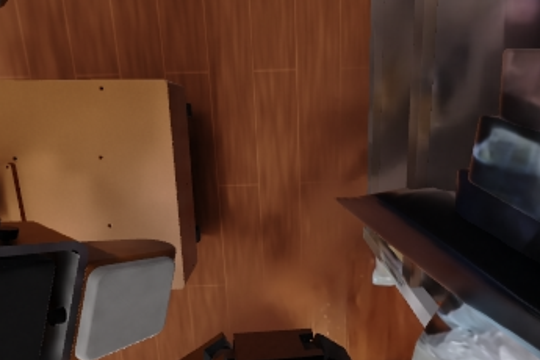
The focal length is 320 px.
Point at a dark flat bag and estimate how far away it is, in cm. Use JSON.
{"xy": [511, 296], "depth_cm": 35.1}
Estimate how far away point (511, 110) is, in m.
0.436
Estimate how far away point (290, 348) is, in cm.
23.0
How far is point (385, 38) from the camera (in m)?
1.005
